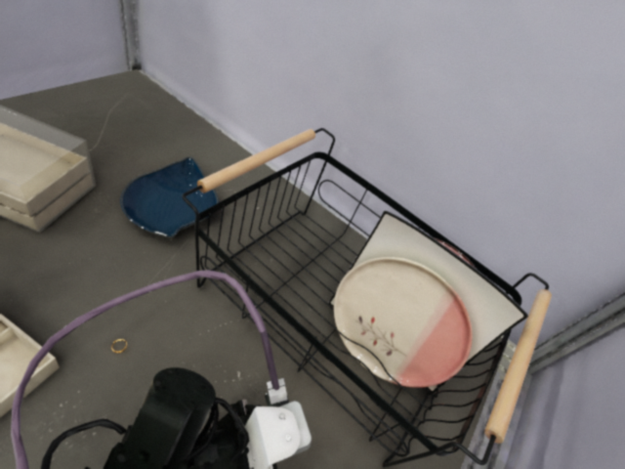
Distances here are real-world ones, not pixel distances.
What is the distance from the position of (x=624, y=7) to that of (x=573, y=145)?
168 millimetres

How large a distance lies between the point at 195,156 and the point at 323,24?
384 mm

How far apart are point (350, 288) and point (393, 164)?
0.903 feet

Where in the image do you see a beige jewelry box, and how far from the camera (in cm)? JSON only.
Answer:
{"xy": [43, 163], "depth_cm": 57.4}

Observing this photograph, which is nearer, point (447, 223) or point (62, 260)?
point (62, 260)

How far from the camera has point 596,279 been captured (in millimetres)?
604

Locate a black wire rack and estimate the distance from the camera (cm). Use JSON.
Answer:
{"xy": [520, 360], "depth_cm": 44.5}

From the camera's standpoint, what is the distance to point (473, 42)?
21.38 inches

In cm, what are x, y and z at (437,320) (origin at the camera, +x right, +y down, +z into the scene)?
(17.8, 12.3, 52.9)

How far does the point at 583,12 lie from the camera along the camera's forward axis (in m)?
0.458

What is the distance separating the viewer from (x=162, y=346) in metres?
0.545

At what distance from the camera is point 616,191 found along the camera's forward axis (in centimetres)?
52.8

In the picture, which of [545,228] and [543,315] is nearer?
[543,315]

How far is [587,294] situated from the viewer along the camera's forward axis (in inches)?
24.55

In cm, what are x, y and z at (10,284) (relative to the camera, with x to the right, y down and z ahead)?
(-44.2, 7.4, 54.6)

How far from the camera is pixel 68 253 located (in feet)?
1.974

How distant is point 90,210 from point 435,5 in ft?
2.162

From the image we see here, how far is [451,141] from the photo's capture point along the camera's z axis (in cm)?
63.2

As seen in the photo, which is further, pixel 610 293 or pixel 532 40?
pixel 610 293
